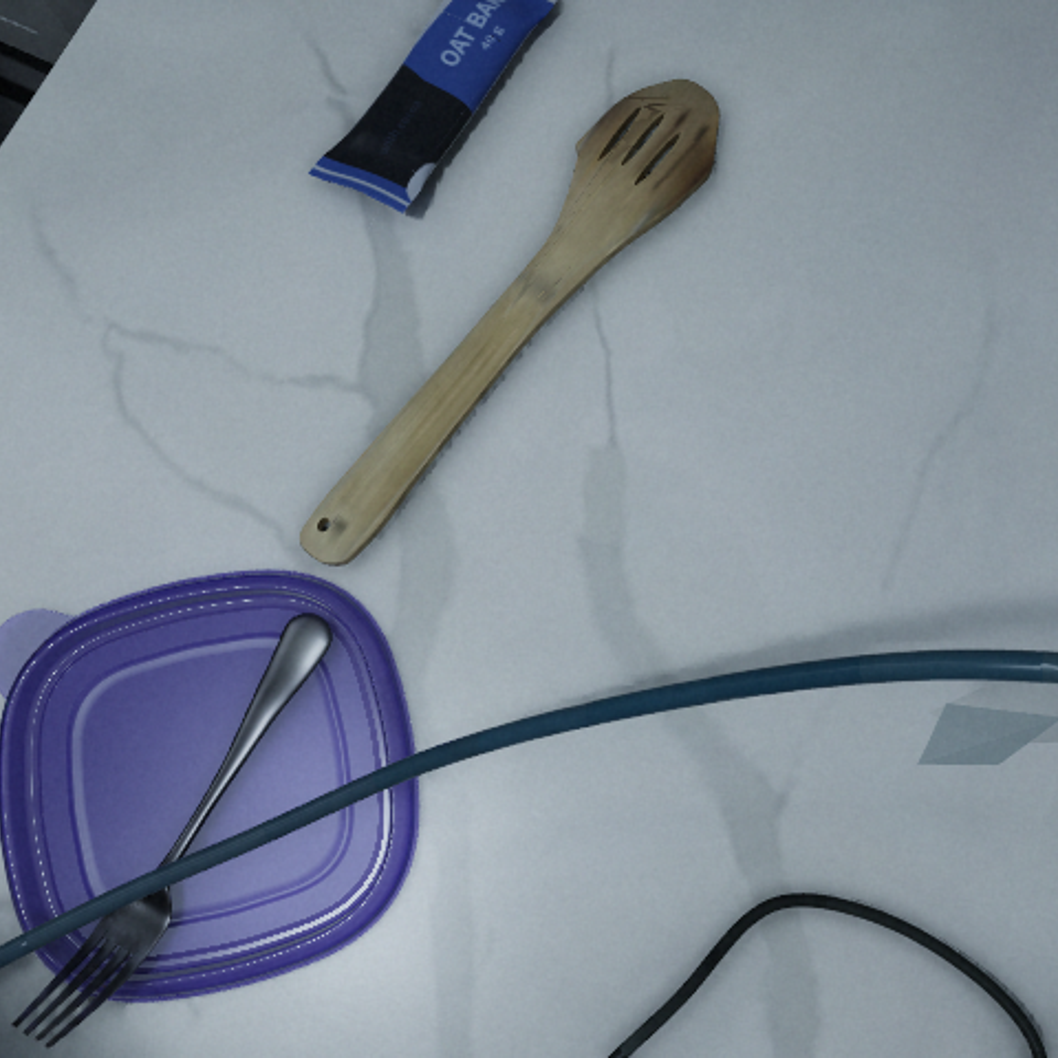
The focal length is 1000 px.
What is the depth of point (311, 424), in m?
0.466
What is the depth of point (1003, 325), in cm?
49.2
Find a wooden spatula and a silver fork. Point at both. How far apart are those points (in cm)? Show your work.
Wooden spatula: pixel (486, 351), depth ~ 46.8 cm
Silver fork: pixel (139, 915), depth ~ 41.2 cm
Offset across the image ~ 27.8 cm
Depth offset = 46.8 - 41.2 = 5.6 cm
Total distance = sqrt(offset across the image**2 + depth offset**2) = sqrt(27.8**2 + 5.6**2) = 28.4 cm
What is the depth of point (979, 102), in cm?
51.8
